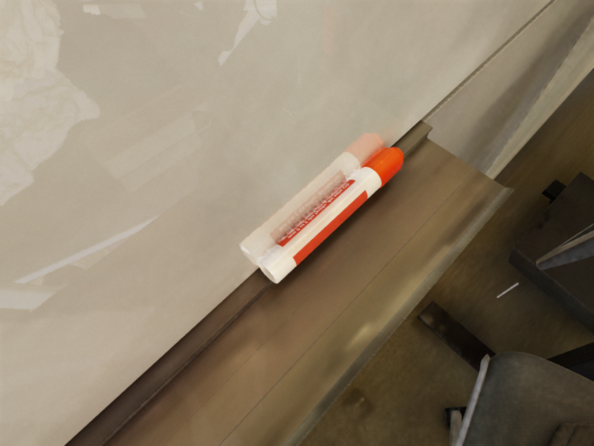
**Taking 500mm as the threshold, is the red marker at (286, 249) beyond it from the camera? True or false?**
False

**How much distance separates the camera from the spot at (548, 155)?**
1414mm

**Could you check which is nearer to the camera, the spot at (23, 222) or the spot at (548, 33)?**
The spot at (23, 222)

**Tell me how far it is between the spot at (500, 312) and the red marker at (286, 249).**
1114mm

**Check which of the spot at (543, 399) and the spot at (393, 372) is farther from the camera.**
The spot at (393, 372)

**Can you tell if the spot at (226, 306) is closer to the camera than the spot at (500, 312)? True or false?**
True

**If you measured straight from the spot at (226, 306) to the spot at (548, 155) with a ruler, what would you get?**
1537mm

